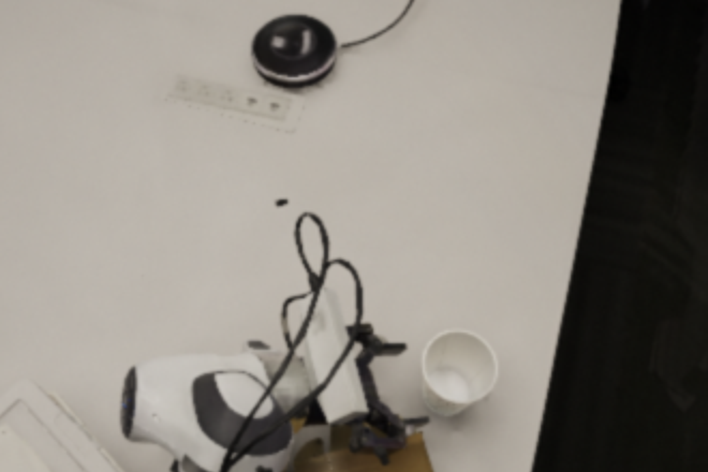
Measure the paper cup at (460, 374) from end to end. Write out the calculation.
Physical size ~ 9.5 cm
Opposite edges: (460, 330), (460, 411)
Apparent size = 411 - 330 = 81 px
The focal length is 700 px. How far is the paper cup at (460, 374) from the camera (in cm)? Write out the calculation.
Depth = focal length * physical size / apparent size = 700 * 9.5 / 81 = 82.1 cm
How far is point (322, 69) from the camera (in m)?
1.088
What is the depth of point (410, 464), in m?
0.820
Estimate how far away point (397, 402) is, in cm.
90.2
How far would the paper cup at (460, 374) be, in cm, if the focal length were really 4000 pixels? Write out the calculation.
Depth = focal length * physical size / apparent size = 4000 * 9.5 / 81 = 469.1 cm
